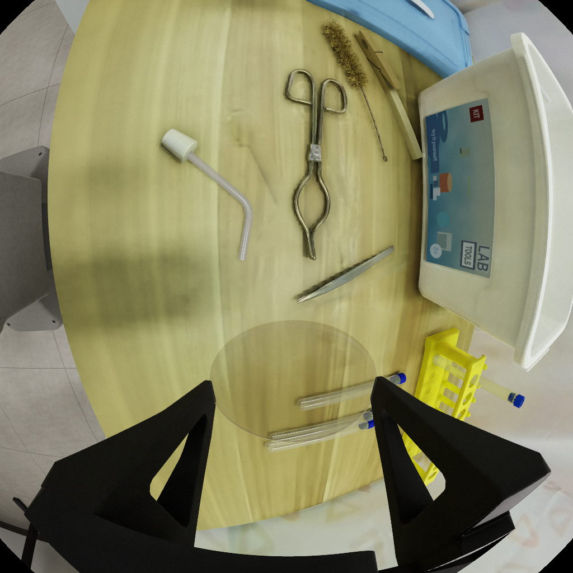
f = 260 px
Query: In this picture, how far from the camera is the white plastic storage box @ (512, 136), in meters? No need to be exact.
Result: Roughly 0.14 m.
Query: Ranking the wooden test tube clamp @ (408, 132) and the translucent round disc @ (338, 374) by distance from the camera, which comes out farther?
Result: The wooden test tube clamp is further.
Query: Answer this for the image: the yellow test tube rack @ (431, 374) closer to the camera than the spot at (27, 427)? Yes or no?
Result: Yes
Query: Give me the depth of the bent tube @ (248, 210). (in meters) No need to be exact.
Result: Close to 0.22 m.
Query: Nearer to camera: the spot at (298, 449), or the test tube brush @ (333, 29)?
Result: The test tube brush @ (333, 29) is nearer.
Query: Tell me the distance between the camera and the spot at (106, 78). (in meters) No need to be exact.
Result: I'd estimate 0.15 m.
